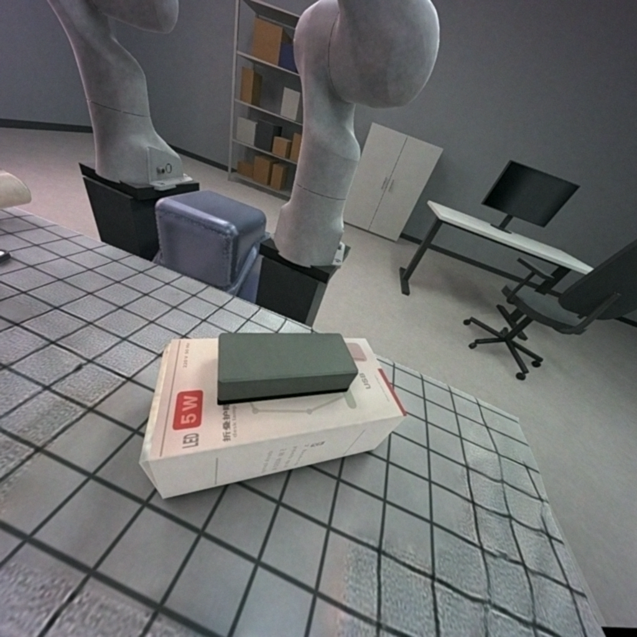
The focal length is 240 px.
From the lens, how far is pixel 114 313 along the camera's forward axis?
0.305 meters

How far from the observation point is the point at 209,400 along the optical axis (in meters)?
0.176

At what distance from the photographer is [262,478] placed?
0.215 m

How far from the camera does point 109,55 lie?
45.1 centimetres

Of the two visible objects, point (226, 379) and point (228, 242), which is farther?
point (228, 242)

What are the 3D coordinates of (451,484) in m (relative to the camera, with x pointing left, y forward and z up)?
(-0.146, 0.260, -0.182)

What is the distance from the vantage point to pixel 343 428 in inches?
7.56

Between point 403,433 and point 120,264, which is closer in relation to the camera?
point 403,433

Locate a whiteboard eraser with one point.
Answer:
(300, 358)

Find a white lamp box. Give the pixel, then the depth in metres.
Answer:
(235,437), 0.162 metres

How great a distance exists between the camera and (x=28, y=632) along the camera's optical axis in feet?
0.428

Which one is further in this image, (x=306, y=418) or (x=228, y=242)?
(x=228, y=242)

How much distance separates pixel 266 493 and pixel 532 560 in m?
0.263

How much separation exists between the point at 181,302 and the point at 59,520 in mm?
252

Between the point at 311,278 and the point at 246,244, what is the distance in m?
0.221

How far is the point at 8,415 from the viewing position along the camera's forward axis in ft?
0.650

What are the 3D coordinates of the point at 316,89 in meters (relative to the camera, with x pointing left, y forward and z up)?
(0.002, 0.379, 0.366)

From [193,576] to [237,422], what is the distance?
0.105 m

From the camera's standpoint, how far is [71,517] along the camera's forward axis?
0.166 metres
